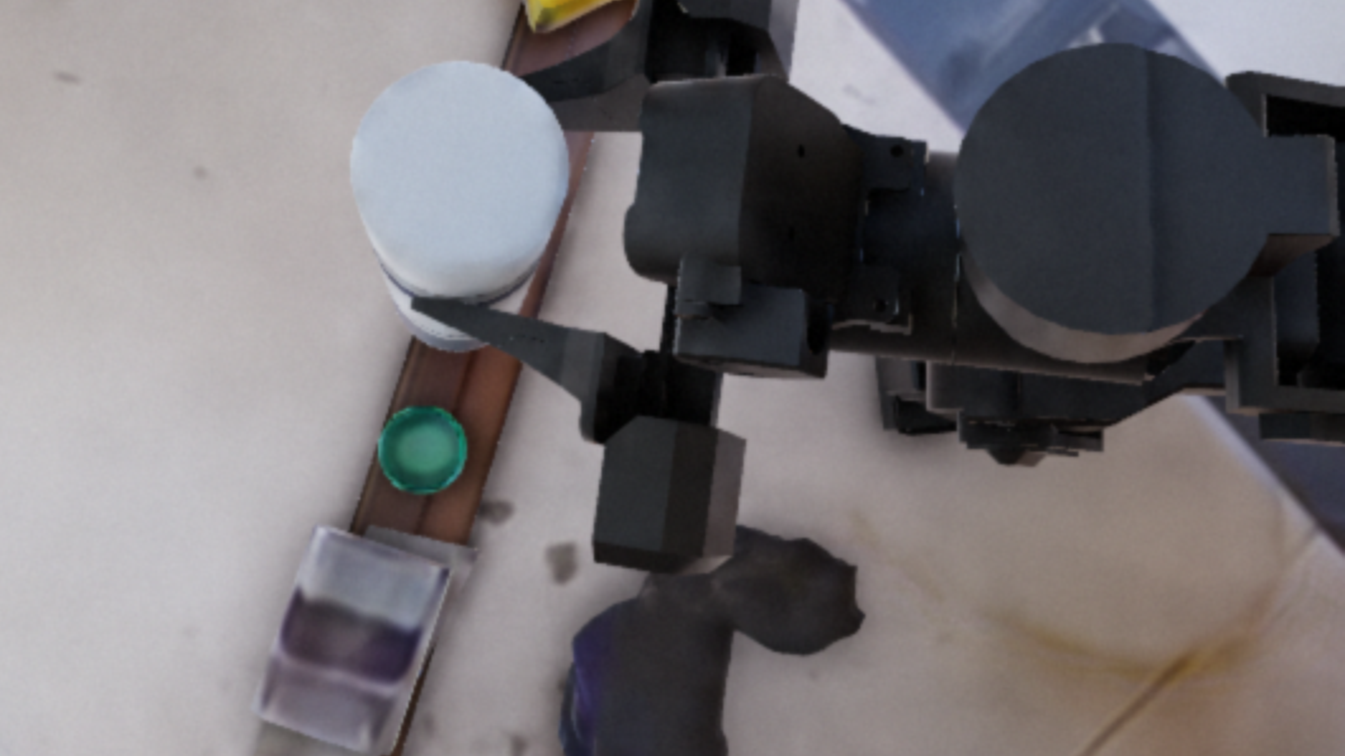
For a two-finger grasp, how wide is the green bottle cap located at (404, 450)? Roughly is fine. Answer: About 0.04 m.
Work out how far the green bottle cap located at (404, 450) is from the camera's viewpoint. Roughly is fine. Answer: About 0.59 m.
